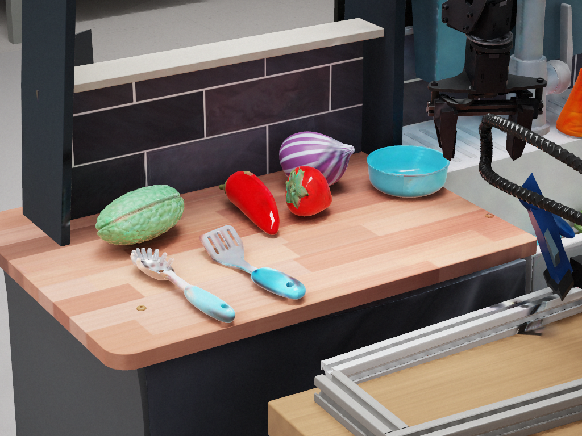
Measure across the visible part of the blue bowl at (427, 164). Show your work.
Actual size ≈ 7.0 cm
Edges: (368, 171), (447, 171)
Size in pixels = 447 − 368 = 79 px
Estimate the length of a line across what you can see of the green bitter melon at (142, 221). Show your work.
Actual size ≈ 4.3 cm
Edges: (131, 191), (149, 240)
Size in pixels = √((149 − 131)² + (240 − 191)²) = 52 px
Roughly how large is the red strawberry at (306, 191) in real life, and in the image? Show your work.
Actual size ≈ 4.3 cm
Edges: (298, 166), (314, 214)
Size in pixels = √((314 − 298)² + (214 − 166)²) = 51 px
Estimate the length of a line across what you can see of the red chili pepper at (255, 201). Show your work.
Actual size ≈ 2.9 cm
Edges: (243, 213), (268, 189)
Size in pixels = √((268 − 243)² + (213 − 189)²) = 35 px
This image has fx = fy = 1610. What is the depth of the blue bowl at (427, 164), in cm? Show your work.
Distance = focal length × actual size ÷ size in pixels = 1610 × 7.0 ÷ 79 = 142.7 cm
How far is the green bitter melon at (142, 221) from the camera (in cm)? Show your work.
Distance = focal length × actual size ÷ size in pixels = 1610 × 4.3 ÷ 52 = 133.1 cm
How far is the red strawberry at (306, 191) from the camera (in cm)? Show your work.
Distance = focal length × actual size ÷ size in pixels = 1610 × 4.3 ÷ 51 = 135.7 cm
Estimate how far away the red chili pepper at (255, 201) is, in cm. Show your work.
Distance = focal length × actual size ÷ size in pixels = 1610 × 2.9 ÷ 35 = 133.4 cm
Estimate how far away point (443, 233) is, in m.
1.342
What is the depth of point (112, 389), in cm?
123.7
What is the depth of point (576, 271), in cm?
125.0
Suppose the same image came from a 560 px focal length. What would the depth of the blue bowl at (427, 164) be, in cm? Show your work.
Distance = focal length × actual size ÷ size in pixels = 560 × 7.0 ÷ 79 = 49.6 cm
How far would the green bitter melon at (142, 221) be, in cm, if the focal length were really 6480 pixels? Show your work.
Distance = focal length × actual size ÷ size in pixels = 6480 × 4.3 ÷ 52 = 535.8 cm
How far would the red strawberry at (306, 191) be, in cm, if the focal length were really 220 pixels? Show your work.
Distance = focal length × actual size ÷ size in pixels = 220 × 4.3 ÷ 51 = 18.5 cm
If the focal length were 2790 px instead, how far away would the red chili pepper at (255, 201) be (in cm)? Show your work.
Distance = focal length × actual size ÷ size in pixels = 2790 × 2.9 ÷ 35 = 231.2 cm
